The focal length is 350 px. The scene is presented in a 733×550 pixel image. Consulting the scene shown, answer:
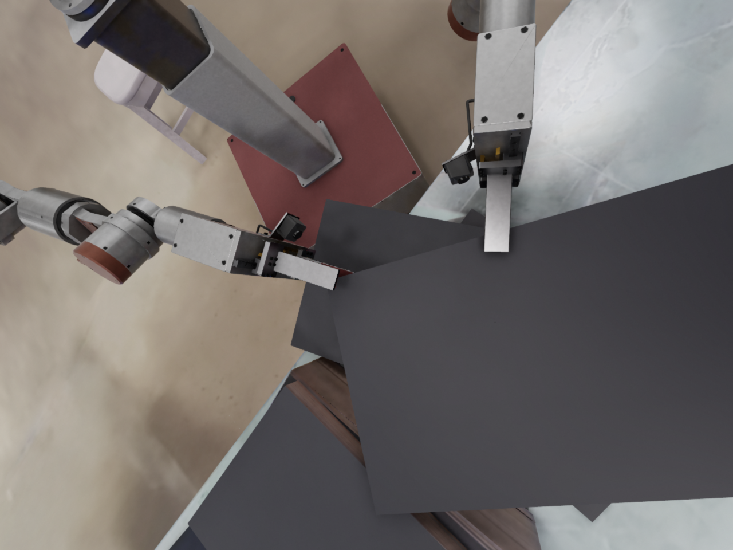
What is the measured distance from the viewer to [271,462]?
45.0 cm

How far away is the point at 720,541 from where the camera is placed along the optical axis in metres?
0.424

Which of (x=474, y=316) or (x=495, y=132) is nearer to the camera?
(x=495, y=132)

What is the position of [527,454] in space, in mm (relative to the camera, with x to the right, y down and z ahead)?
(147, 164, 324)

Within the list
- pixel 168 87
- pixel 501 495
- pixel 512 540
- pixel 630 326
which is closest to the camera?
pixel 630 326

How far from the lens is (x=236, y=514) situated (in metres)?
0.463

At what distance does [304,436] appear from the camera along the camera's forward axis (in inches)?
17.17

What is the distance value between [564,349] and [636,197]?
0.146m

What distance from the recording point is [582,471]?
1.014 feet

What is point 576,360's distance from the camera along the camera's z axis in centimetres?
31.5

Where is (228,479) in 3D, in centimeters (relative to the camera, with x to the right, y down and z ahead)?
(-18.3, 27.1, 47.0)

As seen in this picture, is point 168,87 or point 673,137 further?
point 168,87

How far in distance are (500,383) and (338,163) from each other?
3.399 ft

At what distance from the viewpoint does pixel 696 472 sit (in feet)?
0.928

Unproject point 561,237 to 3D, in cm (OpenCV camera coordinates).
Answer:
(17.9, -3.4, 32.4)

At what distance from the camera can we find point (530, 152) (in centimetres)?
52.4

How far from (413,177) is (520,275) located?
85.5 centimetres

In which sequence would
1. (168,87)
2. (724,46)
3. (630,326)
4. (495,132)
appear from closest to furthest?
(495,132)
(630,326)
(724,46)
(168,87)

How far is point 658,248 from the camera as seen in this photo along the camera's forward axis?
0.299 m

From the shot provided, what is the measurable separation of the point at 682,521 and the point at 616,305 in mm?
352

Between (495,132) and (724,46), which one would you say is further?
(724,46)

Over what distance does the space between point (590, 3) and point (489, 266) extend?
1.511 ft

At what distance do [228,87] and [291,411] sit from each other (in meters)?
0.702
